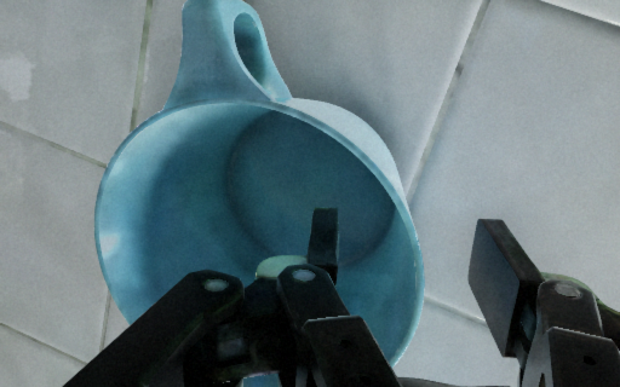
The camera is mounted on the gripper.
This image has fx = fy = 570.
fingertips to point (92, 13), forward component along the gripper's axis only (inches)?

2.8 in forward.

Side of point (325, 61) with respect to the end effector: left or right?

Point (325, 61)? left.

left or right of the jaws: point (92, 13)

left

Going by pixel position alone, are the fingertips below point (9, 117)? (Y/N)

Y.

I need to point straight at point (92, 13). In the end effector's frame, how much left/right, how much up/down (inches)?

The gripper should go 4.4 in left and 2.3 in up.

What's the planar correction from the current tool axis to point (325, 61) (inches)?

To line the gripper up with point (325, 61) in its own frame, it should move 1.0 in left and 1.8 in up.

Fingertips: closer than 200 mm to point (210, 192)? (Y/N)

Y

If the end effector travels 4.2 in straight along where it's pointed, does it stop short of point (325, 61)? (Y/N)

N

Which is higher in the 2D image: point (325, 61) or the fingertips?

Point (325, 61) is higher in the 2D image.

